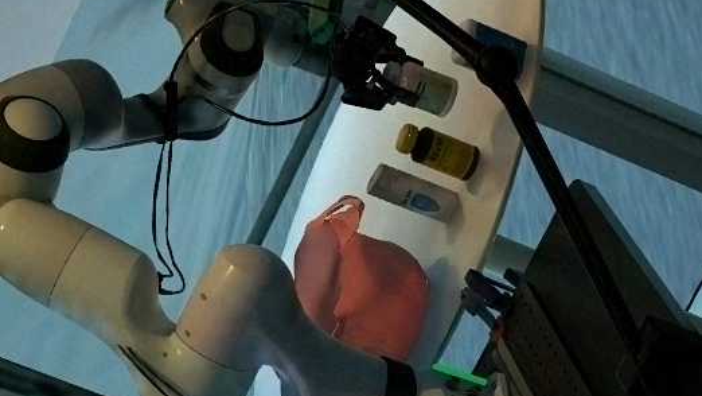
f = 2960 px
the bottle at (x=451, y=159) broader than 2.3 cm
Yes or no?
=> Yes.
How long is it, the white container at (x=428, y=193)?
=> 9 cm.
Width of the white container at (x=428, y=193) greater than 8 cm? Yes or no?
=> No.
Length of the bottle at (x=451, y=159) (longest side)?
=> 9 cm.
